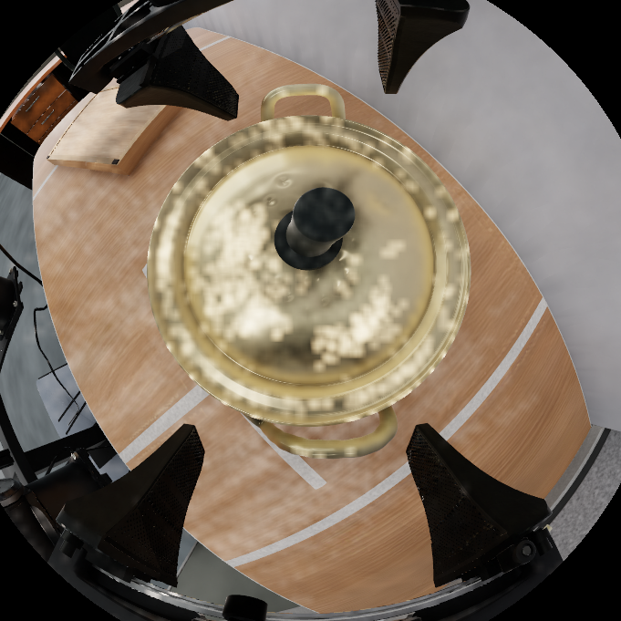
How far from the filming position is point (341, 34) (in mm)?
131

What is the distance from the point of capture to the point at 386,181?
11.6cm

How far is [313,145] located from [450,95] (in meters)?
0.134

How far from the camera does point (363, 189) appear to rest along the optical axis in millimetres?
112

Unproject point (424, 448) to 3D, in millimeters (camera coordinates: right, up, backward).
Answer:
(49, -58, -86)

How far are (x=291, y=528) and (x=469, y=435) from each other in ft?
0.589

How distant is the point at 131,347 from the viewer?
17.7 centimetres

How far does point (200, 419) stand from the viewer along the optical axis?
0.172 m

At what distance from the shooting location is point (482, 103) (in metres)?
0.106

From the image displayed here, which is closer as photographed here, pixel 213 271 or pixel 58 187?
pixel 213 271

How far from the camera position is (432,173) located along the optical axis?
11.0 centimetres

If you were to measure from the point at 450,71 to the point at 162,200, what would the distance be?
0.271 meters

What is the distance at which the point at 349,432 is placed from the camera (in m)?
0.171

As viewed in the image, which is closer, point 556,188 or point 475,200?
point 556,188

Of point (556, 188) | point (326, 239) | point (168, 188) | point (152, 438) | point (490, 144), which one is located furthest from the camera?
point (168, 188)

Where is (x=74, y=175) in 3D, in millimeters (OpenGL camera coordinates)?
(-331, 191, -197)

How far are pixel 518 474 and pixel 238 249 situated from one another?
34.3 cm
